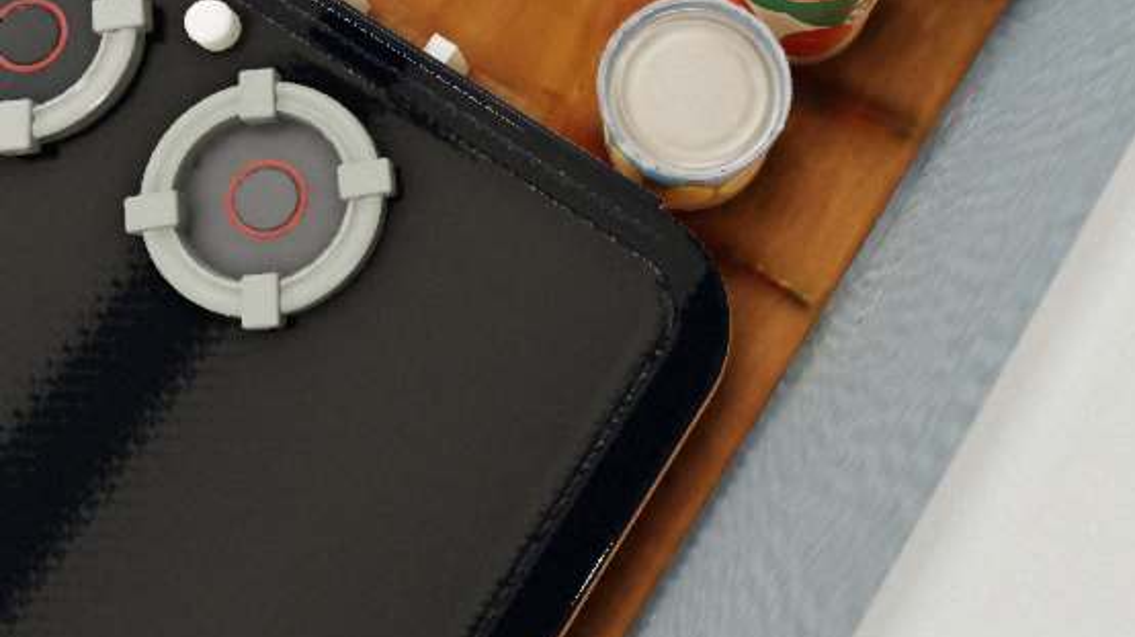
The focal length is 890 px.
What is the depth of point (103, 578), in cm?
29.7
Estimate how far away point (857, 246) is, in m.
0.36
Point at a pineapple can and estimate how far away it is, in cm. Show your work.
Pixel: (695, 95)
Endpoints: (608, 43), (768, 150)
Size in the image = sqrt((768 - 608)**2 + (150 - 43)**2) = 192 px
Actual size ~ 6.9 cm
Depth = focal length * actual size / size in the image = 890 * 6.9 / 192 = 32.0 cm
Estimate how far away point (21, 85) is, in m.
0.33
